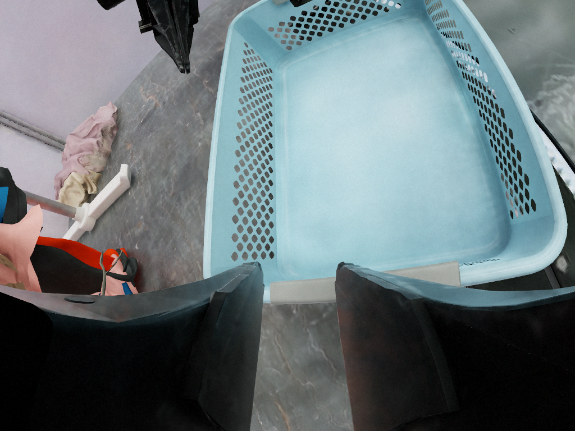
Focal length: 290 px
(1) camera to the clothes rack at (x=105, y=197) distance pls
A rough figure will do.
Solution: 46 cm
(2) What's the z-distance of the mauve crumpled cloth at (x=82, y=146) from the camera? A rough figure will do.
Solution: 51 cm
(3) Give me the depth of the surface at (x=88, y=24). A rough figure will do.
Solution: 50 cm
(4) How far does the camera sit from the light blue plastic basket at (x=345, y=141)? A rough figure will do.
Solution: 26 cm
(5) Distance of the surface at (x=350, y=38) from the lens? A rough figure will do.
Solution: 28 cm
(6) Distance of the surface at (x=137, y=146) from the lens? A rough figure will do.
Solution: 49 cm
